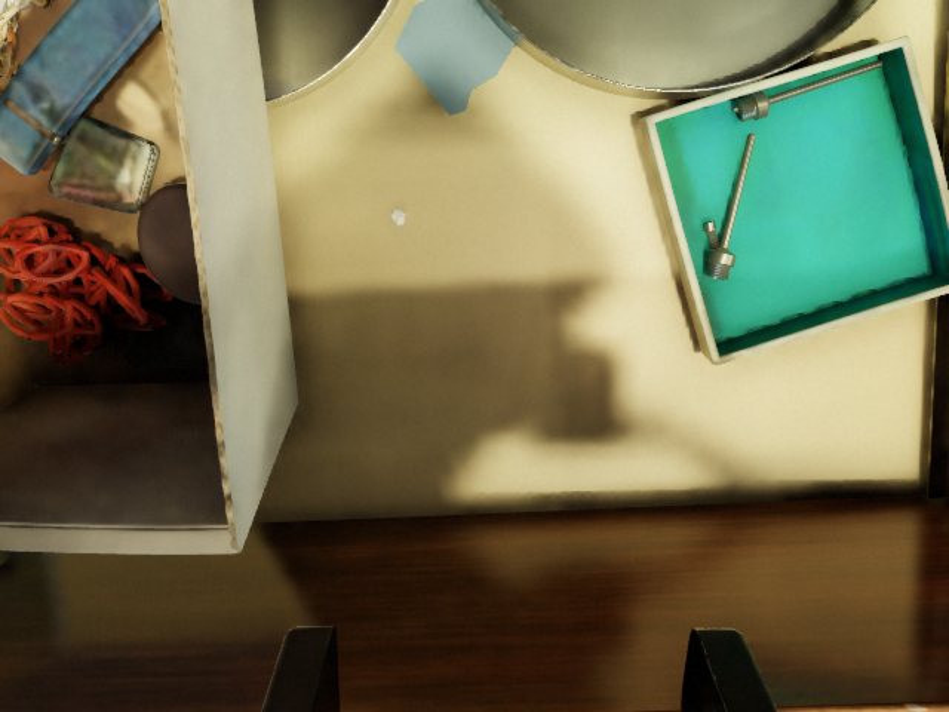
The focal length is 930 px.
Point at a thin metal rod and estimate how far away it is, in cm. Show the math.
Location: (756, 107)
Endpoints: (735, 112), (882, 64)
Apparent size = √((882 − 735)² + (112 − 64)²) = 155 px
Actual size ≈ 4.3 cm
Distance from the camera = focal length × actual size / apparent size = 930 × 4.3 / 155 = 25.8 cm
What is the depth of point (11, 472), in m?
0.225
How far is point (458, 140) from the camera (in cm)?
26.9
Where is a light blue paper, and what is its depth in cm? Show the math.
Location: (450, 54)
Endpoints: (417, 4), (484, 82)
Apparent size = √((484 − 417)² + (82 − 4)²) = 103 px
Actual size ≈ 2.8 cm
Distance from the camera = focal length × actual size / apparent size = 930 × 2.8 / 103 = 25.3 cm
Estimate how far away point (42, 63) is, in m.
0.237
